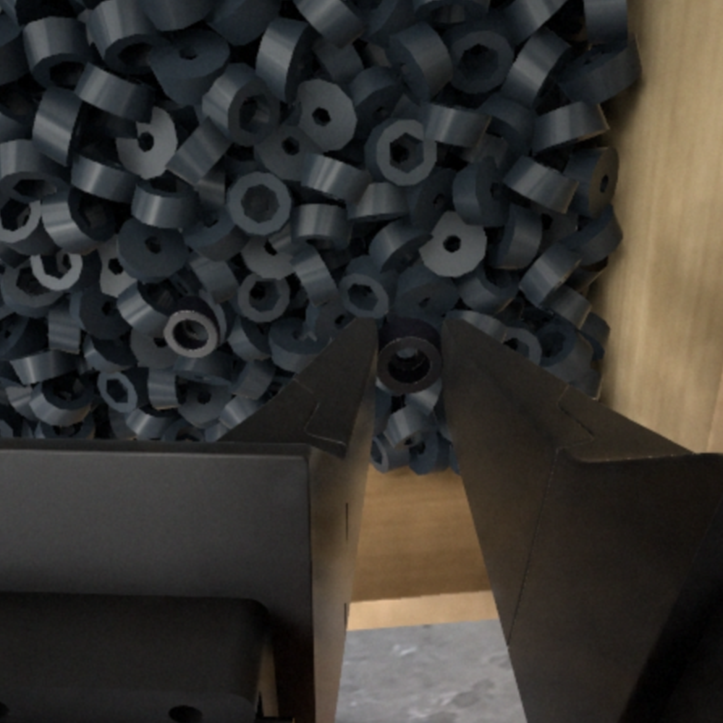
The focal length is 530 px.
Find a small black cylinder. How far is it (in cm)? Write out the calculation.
Location: (403, 369)
Edges: (410, 317), (410, 392)
Span in pixels = 392 - 317 = 75 px
Actual span ≈ 1.6 cm
Distance from the camera = focal length × actual span / span in pixels = 530 × 1.6 / 75 = 11.3 cm
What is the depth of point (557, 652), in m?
0.061
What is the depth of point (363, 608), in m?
0.123
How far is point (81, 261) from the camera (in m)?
0.124
